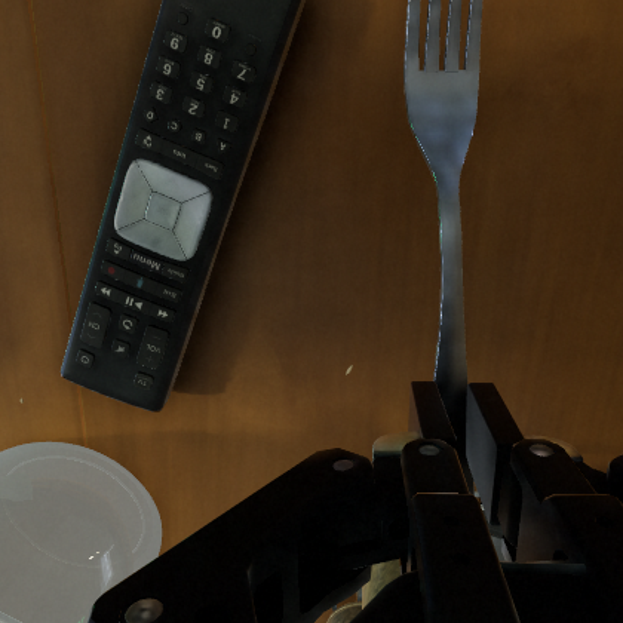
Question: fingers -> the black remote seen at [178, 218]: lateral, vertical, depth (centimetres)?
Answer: left: 9.9 cm / up: 4.5 cm / forward: 8.8 cm

